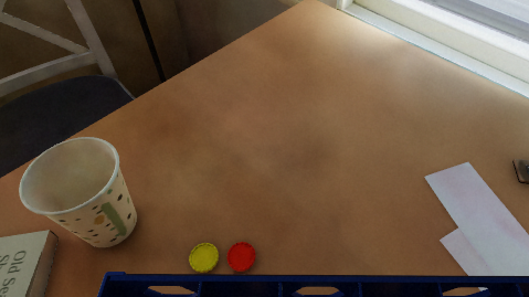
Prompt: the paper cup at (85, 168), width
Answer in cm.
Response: around 12.1cm

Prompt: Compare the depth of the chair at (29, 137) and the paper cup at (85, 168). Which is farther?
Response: the chair

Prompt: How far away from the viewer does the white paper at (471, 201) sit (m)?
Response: around 0.459m

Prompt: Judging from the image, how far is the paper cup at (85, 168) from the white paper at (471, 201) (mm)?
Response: around 460mm

